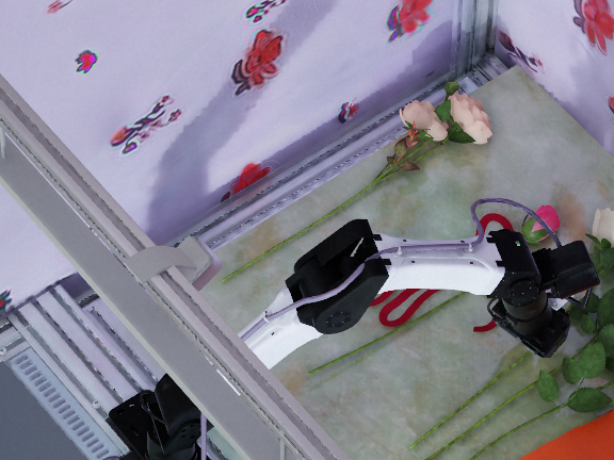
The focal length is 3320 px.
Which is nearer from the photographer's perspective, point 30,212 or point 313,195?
point 30,212

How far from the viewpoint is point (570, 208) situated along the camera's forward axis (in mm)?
4632

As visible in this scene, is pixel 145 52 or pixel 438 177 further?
pixel 438 177

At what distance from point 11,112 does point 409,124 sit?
4.219 ft

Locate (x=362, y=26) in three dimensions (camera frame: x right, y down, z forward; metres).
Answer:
(0.078, -0.284, 4.613)

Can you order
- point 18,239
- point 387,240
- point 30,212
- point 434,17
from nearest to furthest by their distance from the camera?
point 30,212 → point 387,240 → point 18,239 → point 434,17

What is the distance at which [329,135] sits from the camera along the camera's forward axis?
476.1 cm

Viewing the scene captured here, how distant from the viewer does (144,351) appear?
4509mm

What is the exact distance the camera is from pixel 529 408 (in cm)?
443.9

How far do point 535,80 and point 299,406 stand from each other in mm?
1598

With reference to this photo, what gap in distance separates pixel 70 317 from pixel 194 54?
41.3 cm

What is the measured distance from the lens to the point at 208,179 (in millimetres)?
4629

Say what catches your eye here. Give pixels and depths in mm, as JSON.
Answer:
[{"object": "rose", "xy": [609, 235], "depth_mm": 4549}, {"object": "peach flowers", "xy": [418, 124], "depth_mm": 4657}, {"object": "red ribbon", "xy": [392, 304], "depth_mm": 4533}]

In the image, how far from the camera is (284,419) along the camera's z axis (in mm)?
3245

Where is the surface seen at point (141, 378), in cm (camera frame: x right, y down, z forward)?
(-22.3, 20.0, 446.3)

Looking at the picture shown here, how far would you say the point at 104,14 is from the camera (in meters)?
4.192

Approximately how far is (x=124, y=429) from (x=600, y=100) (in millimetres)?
827

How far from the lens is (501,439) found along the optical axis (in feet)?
14.356
